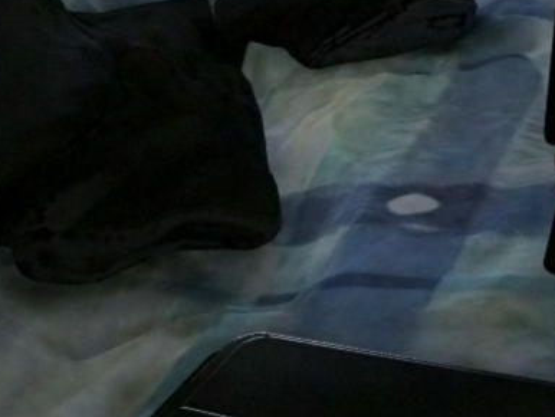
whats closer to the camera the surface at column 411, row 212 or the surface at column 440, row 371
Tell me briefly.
I'd say the surface at column 440, row 371.
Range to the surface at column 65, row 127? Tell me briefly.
Approximately 66.7 centimeters.
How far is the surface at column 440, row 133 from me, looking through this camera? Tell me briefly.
About 67.7 centimeters from the camera.
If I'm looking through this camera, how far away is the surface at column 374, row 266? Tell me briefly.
Maybe 53.6 centimeters.
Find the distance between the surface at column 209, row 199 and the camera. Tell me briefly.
58.9 centimeters, roughly.
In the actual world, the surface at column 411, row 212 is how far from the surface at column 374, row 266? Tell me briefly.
Just about 6.6 centimeters.
